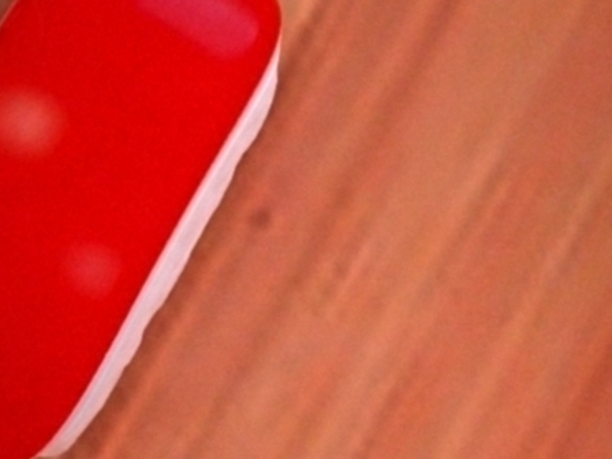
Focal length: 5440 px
[request] Give me the depth of pixel x=294, y=294.
[reply] 0.577 meters
[request] So how far away from us is pixel x=183, y=105 in this picture?
[reply] 0.551 meters
[request] Quick check: how far is pixel x=183, y=105 from pixel x=430, y=400?
[reply] 0.046 meters
[request] How far does the camera sit from pixel x=161, y=245?
[reply] 0.551 meters
[request] What's the z-distance of pixel x=545, y=361 from the camera?
[reply] 0.576 meters
